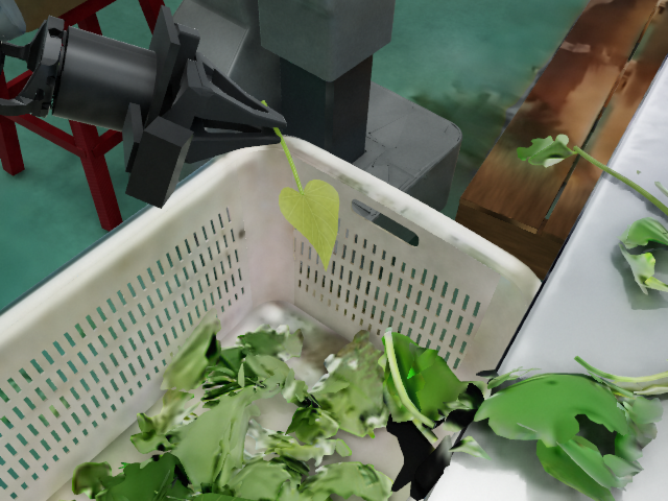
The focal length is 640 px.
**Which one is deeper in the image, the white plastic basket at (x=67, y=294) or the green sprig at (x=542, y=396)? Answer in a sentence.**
Of the green sprig at (x=542, y=396) and the white plastic basket at (x=67, y=294), the one farther from the camera is the white plastic basket.

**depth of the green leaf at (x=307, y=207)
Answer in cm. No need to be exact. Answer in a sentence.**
The camera sees the green leaf at (x=307, y=207) at a depth of 47 centimetres.

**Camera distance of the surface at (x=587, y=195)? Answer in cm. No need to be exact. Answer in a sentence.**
Along the camera's viewing axis, the surface at (x=587, y=195) is 136 centimetres out.

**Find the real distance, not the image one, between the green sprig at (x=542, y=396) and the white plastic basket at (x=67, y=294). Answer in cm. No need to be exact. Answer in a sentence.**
Taking depth into account, the green sprig at (x=542, y=396) and the white plastic basket at (x=67, y=294) are 51 centimetres apart.

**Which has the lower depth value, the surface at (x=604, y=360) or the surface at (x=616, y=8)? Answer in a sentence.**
Of the surface at (x=604, y=360) and the surface at (x=616, y=8), the shallower in depth is the surface at (x=604, y=360).

